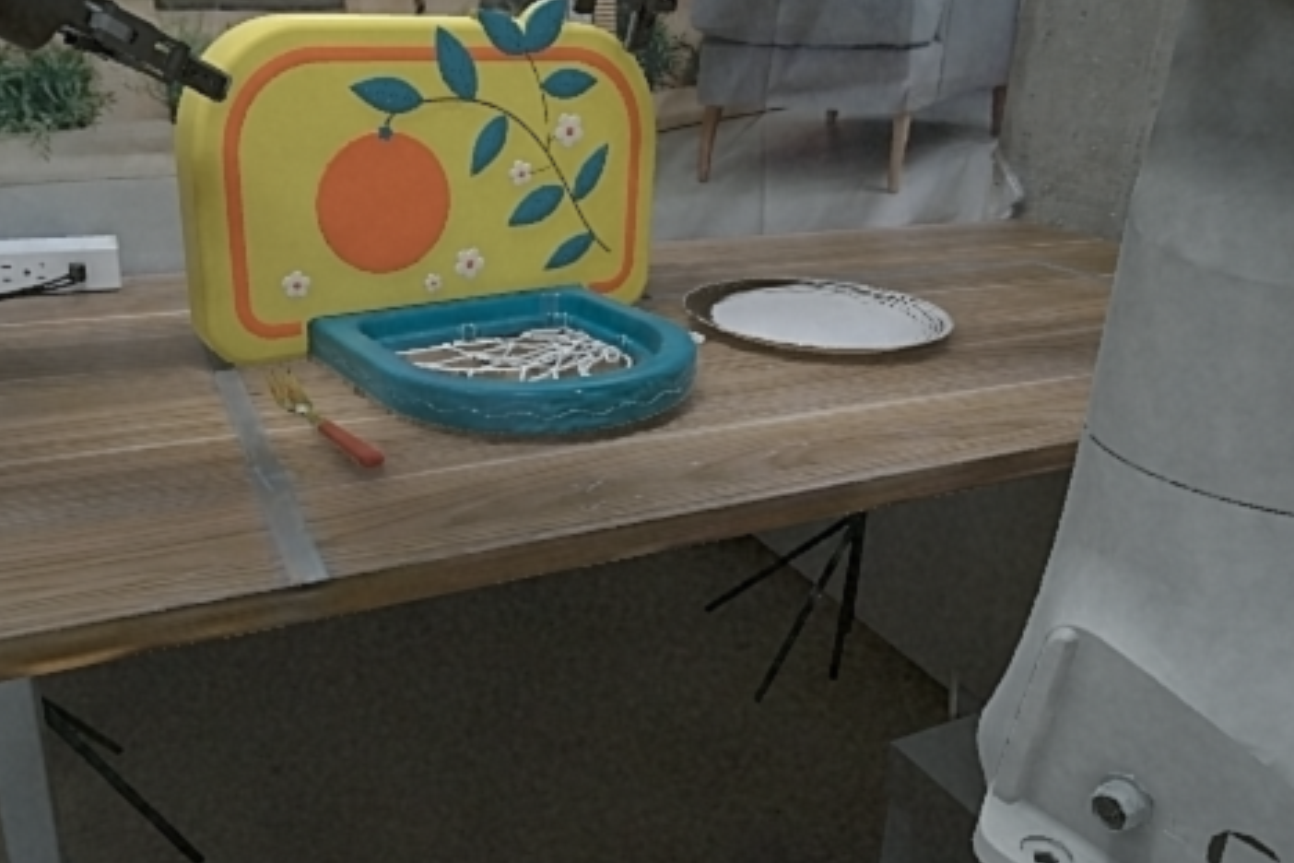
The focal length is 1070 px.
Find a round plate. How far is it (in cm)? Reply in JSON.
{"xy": [833, 311], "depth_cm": 111.3}
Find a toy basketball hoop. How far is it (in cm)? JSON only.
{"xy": [410, 134], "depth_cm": 89.9}
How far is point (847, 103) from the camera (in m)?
1.524
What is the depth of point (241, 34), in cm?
81.9
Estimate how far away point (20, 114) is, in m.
1.096
